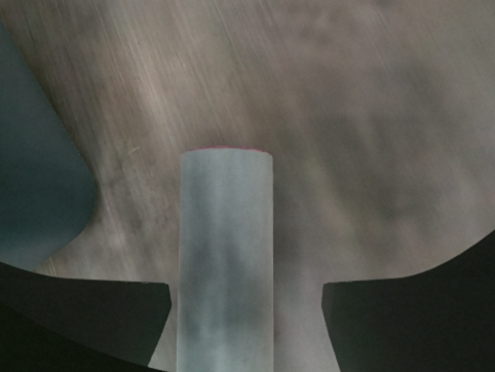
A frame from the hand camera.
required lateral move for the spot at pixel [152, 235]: Left.
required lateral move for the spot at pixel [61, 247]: Left.
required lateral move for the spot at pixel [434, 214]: Right.
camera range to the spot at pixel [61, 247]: 6.4 inches.
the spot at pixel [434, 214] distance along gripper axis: 1.4 inches.
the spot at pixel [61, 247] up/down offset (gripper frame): 0.4 inches down.
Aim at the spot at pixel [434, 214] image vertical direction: Up.
